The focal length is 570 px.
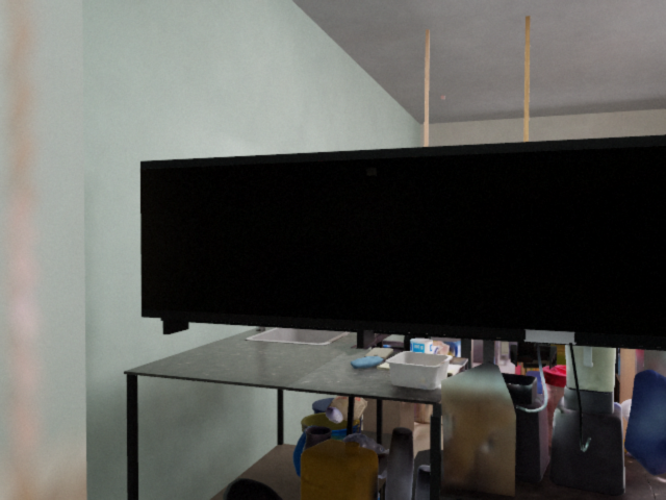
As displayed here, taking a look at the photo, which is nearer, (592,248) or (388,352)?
(592,248)

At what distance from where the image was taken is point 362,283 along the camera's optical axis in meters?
1.56

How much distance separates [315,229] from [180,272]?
0.46 metres

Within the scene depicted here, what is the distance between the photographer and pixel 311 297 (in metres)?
1.61

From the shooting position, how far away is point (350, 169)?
1.57 m

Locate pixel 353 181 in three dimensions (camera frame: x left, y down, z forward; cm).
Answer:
(-5.5, -18.6, 156.6)

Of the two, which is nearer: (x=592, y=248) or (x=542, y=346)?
(x=592, y=248)

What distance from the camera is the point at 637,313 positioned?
1342 millimetres

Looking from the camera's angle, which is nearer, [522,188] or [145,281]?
[522,188]

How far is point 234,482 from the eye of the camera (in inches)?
76.22

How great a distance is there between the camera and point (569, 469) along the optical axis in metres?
1.54

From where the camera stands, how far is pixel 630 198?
1.34 metres

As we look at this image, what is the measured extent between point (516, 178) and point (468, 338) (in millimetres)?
450

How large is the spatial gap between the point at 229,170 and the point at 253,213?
5.86 inches

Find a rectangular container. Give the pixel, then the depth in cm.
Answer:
(414, 371), 162.9 cm

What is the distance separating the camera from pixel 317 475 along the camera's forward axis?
1753 mm

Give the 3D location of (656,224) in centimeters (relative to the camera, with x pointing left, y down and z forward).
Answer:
(-74.6, -5.9, 132.5)

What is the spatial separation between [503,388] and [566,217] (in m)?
0.45
